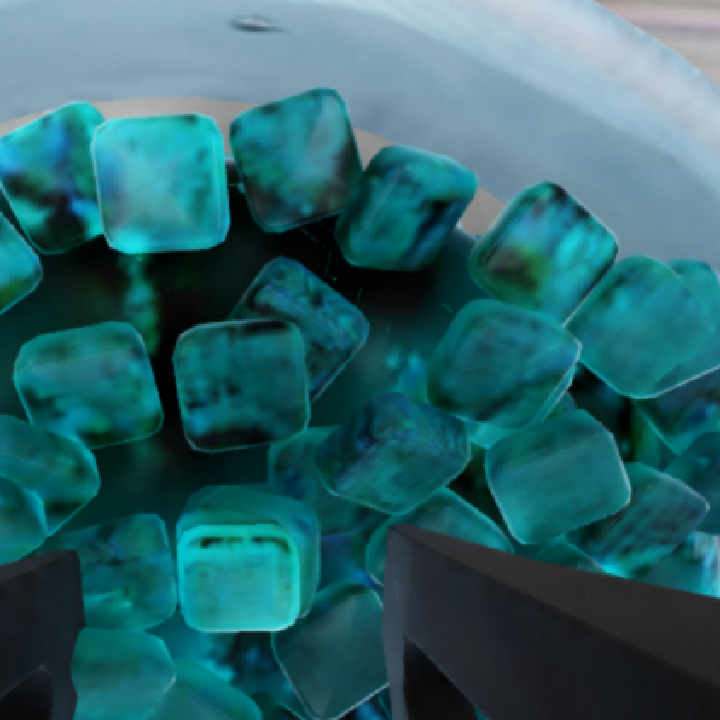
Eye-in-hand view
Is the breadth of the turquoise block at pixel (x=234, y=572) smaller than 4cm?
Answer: yes
